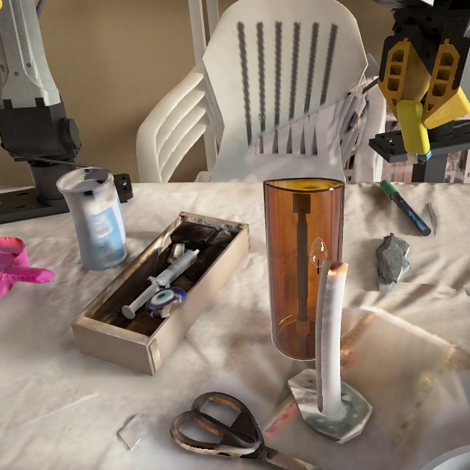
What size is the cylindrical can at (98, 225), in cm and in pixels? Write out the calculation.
Physical span ≈ 12.4 cm
Edge pixels: (80, 168), (112, 267)
Span in pixels = √((112 − 80)² + (267 − 168)²) = 104 px
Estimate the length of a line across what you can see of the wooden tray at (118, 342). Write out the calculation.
Physical span ≈ 10.0 cm
Edge pixels: (130, 262), (200, 315)
Span in pixels = √((200 − 130)² + (315 − 262)²) = 88 px
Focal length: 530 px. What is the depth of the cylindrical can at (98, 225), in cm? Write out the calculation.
Depth = focal length × physical span ÷ span in pixels = 530 × 12.4 ÷ 104 = 63.2 cm
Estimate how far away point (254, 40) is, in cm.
134.9
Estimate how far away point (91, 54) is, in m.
2.056
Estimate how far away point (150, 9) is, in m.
1.957
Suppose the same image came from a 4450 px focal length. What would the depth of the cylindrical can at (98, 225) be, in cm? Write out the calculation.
Depth = focal length × physical span ÷ span in pixels = 4450 × 12.4 ÷ 104 = 530.6 cm
